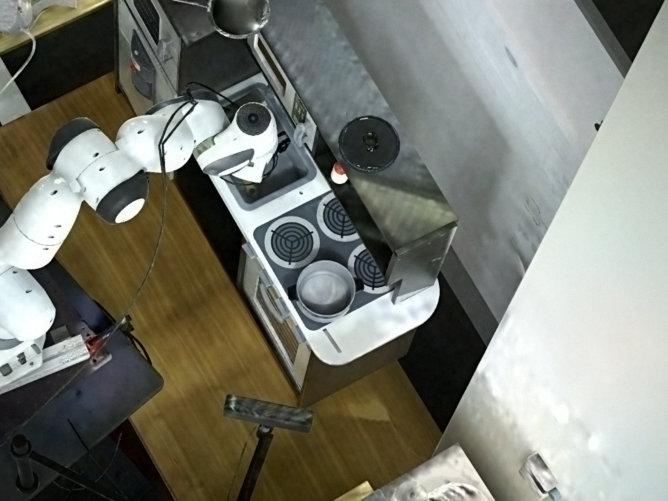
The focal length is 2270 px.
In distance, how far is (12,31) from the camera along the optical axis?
5.04m

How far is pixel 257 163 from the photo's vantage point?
4.65 meters

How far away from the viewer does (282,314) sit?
4823 millimetres

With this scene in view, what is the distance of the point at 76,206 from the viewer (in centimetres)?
421.6

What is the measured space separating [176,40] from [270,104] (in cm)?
38.8

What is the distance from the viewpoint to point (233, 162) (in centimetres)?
455.3

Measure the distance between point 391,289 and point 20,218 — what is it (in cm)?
91.8

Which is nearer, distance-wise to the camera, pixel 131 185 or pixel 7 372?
pixel 131 185

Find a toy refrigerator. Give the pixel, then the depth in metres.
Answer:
[156, 25], 4.699 metres

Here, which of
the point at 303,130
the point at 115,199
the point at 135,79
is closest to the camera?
the point at 115,199

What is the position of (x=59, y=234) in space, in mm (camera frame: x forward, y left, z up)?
(4236, 513, 30)

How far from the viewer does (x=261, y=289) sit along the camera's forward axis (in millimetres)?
4903

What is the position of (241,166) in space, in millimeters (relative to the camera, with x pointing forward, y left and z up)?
(4592, 187, 171)

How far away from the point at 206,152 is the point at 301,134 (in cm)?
19.5

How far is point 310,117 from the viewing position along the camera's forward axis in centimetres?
454.1

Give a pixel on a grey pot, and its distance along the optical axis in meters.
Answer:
(322, 295), 4.781 meters

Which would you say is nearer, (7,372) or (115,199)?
(115,199)

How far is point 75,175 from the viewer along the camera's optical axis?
13.842 feet

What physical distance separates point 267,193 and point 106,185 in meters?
0.77
